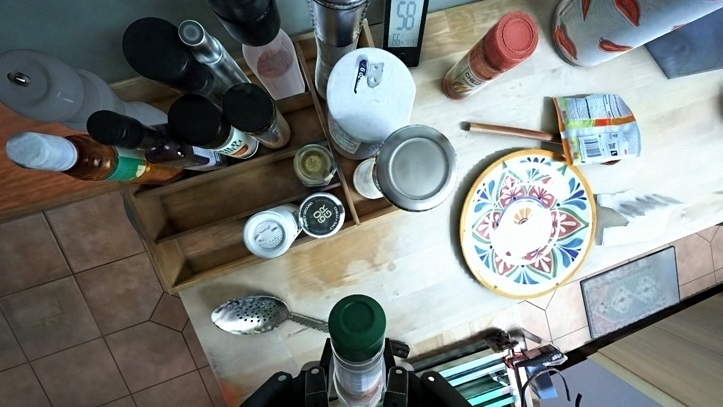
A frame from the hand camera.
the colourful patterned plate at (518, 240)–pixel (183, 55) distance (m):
0.521
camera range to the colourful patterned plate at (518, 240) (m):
0.392
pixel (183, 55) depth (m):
0.185
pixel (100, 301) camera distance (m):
1.148
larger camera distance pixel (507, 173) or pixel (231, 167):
pixel (507, 173)
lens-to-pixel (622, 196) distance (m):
0.412
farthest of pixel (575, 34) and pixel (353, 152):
pixel (575, 34)
